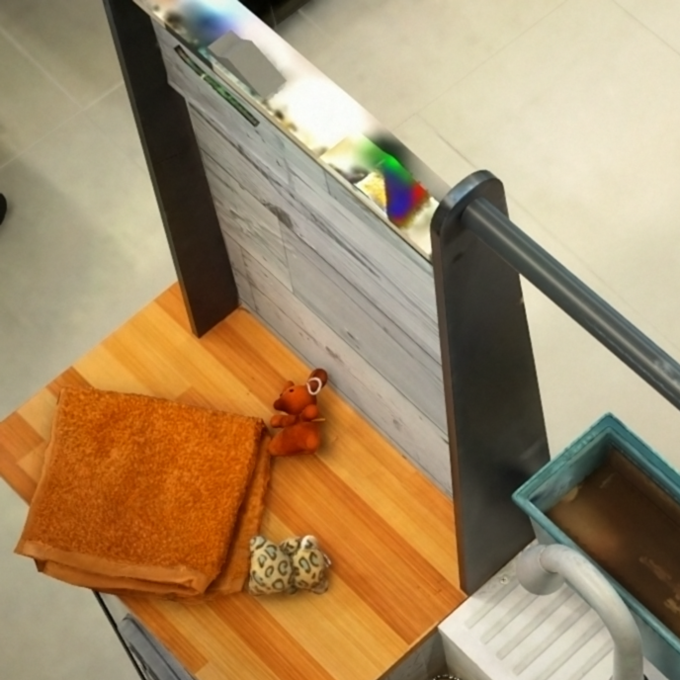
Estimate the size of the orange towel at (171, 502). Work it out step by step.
Real span ~ 19.1 cm
Endpoints: (40, 476), (261, 521)
Span in the image = sqrt((261 - 40)**2 + (521 - 476)**2) = 226 px
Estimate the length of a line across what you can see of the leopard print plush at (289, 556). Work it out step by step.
Real span ~ 4.6 cm
Endpoints: (289, 593), (290, 536)
Span in the image = sqrt((290 - 289)**2 + (593 - 536)**2) = 57 px
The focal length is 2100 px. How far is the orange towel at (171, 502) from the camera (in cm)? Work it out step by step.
Distance from the camera = focal length * real span / span in the image = 2100 * 19.1 / 226 = 177.5 cm
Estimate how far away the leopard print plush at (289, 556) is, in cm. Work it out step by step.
Distance from the camera = focal length * real span / span in the image = 2100 * 4.6 / 57 = 169.5 cm
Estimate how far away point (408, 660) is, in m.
1.675
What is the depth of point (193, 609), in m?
1.680
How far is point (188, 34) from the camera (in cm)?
136.7
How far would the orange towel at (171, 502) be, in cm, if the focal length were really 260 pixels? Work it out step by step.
Distance from the camera = focal length * real span / span in the image = 260 * 19.1 / 226 = 22.0 cm
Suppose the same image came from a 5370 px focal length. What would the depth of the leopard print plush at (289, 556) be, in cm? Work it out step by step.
Distance from the camera = focal length * real span / span in the image = 5370 * 4.6 / 57 = 433.4 cm
